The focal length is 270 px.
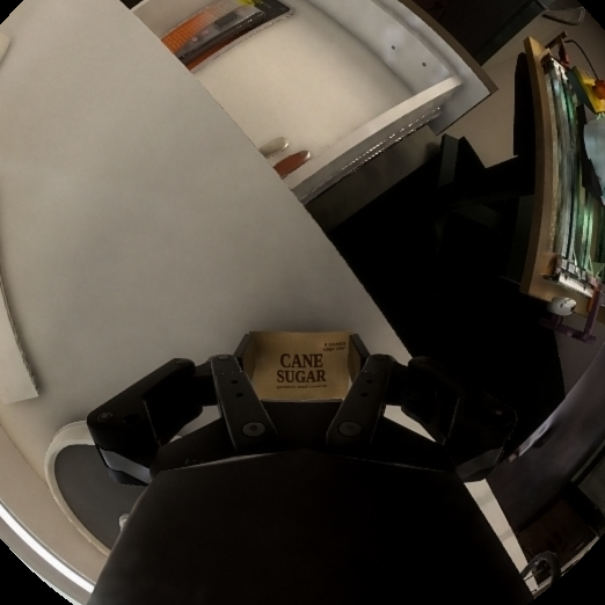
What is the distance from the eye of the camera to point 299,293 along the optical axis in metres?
0.180

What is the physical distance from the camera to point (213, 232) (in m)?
0.171

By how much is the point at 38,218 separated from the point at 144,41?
0.196 meters

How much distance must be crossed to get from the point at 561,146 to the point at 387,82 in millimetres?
351

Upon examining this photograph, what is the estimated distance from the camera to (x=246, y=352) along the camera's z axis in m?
0.134

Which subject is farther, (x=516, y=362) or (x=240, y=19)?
(x=516, y=362)

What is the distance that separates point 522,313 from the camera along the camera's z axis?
1.084m

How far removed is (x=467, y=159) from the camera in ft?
3.081

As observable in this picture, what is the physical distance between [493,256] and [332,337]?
1.244 m

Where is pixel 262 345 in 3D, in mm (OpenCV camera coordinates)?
(-24, 26, 159)

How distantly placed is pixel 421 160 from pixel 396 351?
1.077 m

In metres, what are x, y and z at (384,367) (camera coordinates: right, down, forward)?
(0.034, 0.027, 0.108)

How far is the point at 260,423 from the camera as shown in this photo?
0.221 feet

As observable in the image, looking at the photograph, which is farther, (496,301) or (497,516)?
(496,301)

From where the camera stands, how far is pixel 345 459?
3.3 cm

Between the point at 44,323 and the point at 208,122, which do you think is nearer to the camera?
the point at 208,122

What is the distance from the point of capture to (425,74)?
9.11 inches
